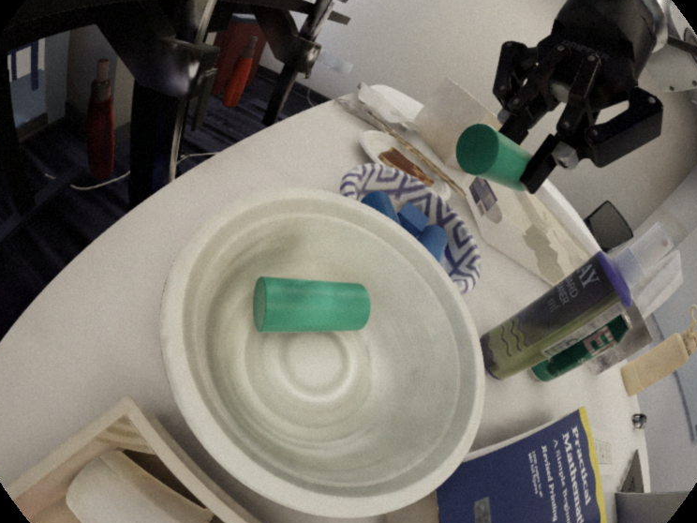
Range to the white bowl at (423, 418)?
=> Close to 5.0 in.
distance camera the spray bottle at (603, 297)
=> Roughly 5.5 in from the viewpoint.
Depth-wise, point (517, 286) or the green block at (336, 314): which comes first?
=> Should be the green block at (336, 314).
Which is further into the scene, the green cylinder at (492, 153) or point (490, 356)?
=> That's point (490, 356).
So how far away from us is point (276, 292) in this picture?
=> Close to 5.2 in.
